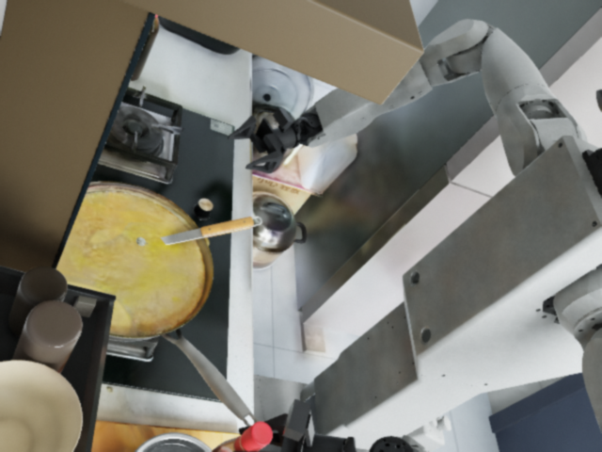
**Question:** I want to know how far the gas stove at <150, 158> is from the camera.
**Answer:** Roughly 1.4 m

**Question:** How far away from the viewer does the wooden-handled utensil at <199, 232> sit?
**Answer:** Roughly 1.2 m

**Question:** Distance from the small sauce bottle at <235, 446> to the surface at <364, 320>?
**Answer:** Roughly 1.5 m

